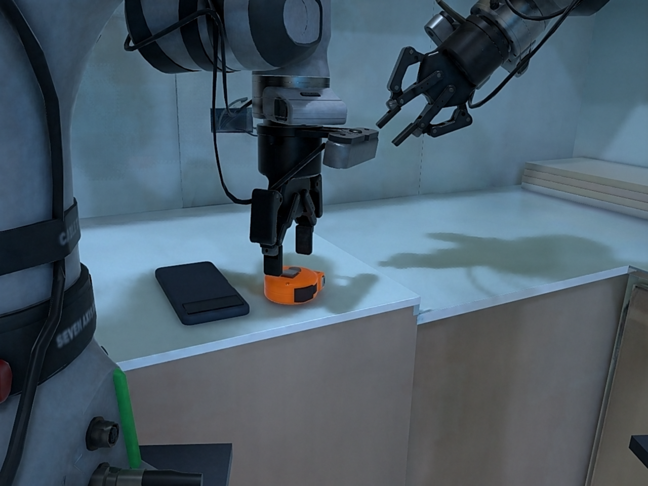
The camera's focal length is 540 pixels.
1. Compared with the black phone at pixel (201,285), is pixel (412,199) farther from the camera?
Yes.
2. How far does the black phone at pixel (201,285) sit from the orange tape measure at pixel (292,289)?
121 millimetres.
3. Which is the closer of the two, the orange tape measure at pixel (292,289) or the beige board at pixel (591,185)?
The orange tape measure.
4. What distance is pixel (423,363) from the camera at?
790 millimetres.
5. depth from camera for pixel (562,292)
905 millimetres.
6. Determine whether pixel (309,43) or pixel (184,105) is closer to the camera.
Pixel (309,43).
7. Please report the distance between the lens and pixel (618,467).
1034 millimetres.
